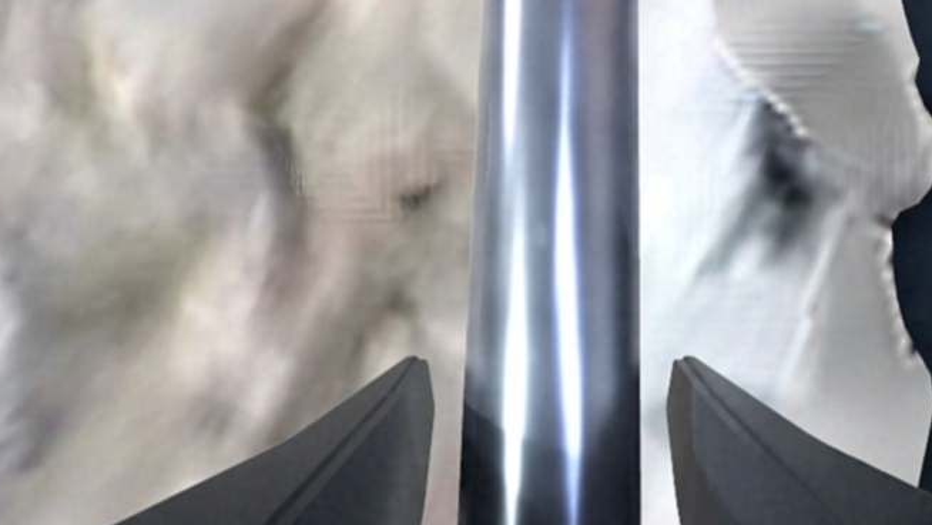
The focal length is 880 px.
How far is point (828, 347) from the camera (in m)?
0.152
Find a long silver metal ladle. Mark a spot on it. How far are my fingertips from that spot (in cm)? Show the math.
Where the fingertips would meet: at (551, 380), depth ≈ 11.6 cm
Long silver metal ladle: at (576, 430), depth ≈ 8.9 cm
Ahead = object depth - fingertip depth = 8.9 - 11.6 = -2.7 cm
Right of the fingertips ≈ 0.2 cm
Down from the fingertips ≈ 0.0 cm
Total distance = √(ahead² + right² + down²) = √((-2.7)² + 0.2² + 0.0²) = 2.7 cm
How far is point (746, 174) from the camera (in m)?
0.166
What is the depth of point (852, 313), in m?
0.154
